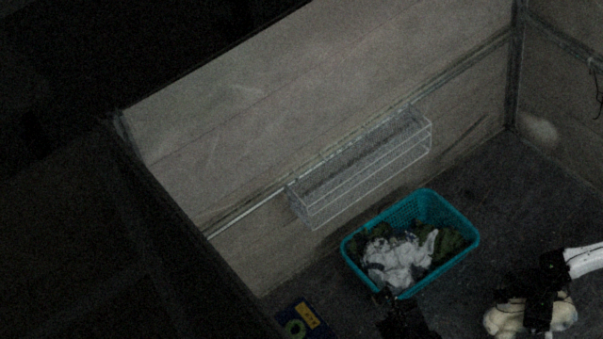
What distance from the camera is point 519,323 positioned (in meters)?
2.348

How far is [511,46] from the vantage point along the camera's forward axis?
8.951 feet

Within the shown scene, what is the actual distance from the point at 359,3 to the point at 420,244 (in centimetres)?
82.3

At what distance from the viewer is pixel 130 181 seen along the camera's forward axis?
1.925 m

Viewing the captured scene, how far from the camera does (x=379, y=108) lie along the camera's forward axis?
2.510 meters

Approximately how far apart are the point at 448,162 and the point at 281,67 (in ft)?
3.181

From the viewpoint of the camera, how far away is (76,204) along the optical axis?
6.574ft

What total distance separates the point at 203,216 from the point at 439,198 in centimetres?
76.5

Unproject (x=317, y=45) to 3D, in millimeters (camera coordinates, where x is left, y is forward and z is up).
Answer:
(-38, 2174, 300)

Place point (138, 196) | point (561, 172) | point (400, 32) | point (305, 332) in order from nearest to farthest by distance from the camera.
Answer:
1. point (138, 196)
2. point (400, 32)
3. point (305, 332)
4. point (561, 172)

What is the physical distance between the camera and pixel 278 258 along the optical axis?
265.8cm

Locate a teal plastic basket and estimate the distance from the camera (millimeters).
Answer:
[424,201], 2739 millimeters

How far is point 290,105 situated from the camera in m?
2.253

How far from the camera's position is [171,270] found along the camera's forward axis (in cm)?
218.2

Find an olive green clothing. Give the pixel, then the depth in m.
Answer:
[356, 253], 2.638 m

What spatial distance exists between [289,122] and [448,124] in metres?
0.702

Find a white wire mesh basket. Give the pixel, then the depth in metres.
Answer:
(296, 197), 2.372 metres

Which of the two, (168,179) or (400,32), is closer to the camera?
(168,179)

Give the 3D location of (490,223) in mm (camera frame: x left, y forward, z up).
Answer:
(-575, 2736, -165)

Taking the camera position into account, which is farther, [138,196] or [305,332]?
[305,332]
